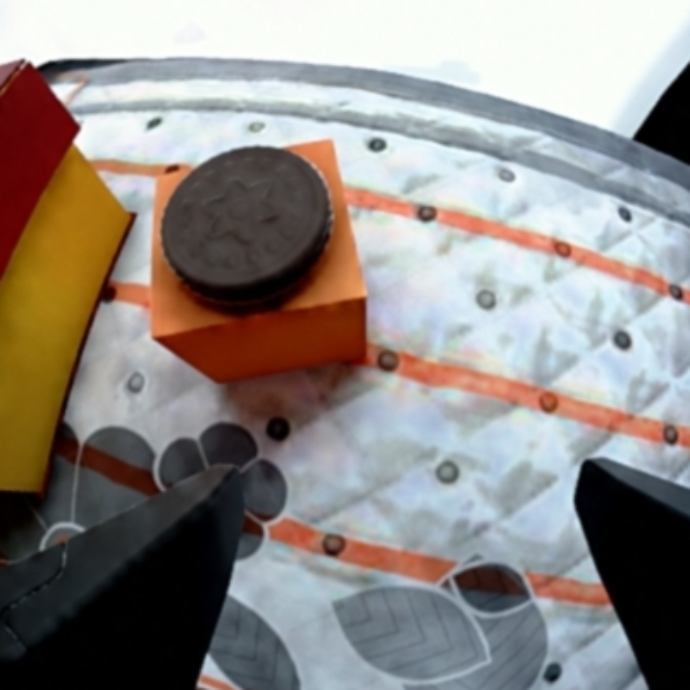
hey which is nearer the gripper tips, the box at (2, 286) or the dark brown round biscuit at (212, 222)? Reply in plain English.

The dark brown round biscuit, it's closer.

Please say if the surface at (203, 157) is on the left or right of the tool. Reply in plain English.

I'd say left.

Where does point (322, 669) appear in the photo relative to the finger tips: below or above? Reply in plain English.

Point (322, 669) appears below the finger tips in the photo.

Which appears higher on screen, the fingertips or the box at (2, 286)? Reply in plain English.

In the photo, the box at (2, 286) appears higher than the fingertips.

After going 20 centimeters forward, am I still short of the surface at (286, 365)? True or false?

False

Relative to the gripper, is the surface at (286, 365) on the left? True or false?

True

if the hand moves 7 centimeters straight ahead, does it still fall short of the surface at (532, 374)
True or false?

True

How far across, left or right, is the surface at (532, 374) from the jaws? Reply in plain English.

5.6 centimeters right.

